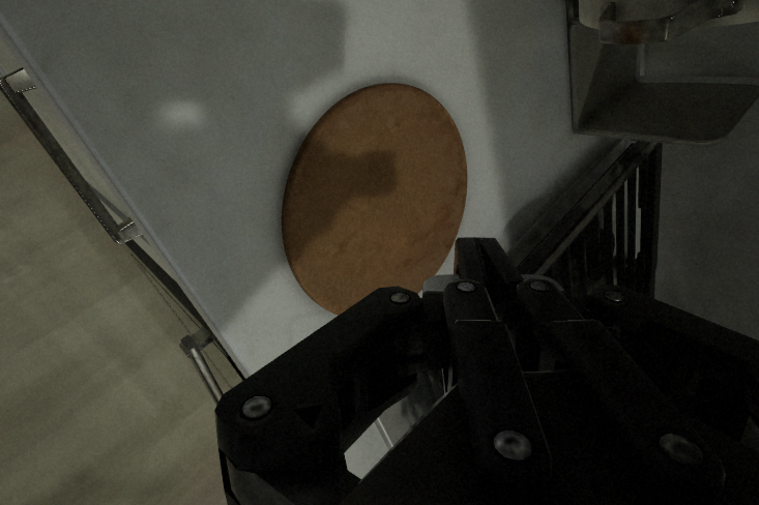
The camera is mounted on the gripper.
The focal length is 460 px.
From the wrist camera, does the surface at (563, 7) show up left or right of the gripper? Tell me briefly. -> From what I can see, right.
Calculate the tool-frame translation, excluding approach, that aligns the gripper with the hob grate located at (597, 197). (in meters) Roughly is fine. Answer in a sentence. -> Shift 0.21 metres right and 0.09 metres down.
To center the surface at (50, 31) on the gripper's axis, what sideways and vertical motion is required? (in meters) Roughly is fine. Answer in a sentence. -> I'd say 0.18 metres left and 0.08 metres up.
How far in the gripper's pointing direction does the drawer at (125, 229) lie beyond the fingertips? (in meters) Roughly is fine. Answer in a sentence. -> The drawer is 0.20 metres ahead.
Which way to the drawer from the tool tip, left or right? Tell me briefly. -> Left.
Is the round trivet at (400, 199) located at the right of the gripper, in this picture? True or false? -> false
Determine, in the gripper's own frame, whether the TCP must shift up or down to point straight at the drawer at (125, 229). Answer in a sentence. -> Shift down.
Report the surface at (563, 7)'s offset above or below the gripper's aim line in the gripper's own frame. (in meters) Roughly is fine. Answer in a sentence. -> Move the gripper 0.11 metres up.
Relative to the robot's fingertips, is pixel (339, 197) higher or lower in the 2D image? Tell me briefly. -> In the 2D image, pixel (339, 197) appears higher than the robot's fingertips.
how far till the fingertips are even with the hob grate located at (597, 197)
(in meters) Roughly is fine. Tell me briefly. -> About 0.35 metres along the axis.
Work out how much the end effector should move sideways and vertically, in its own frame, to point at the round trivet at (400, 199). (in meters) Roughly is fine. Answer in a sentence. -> Shift 0.02 metres left and 0.04 metres down.
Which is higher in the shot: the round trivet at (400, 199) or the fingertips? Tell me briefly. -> The round trivet at (400, 199) is higher in the shot.
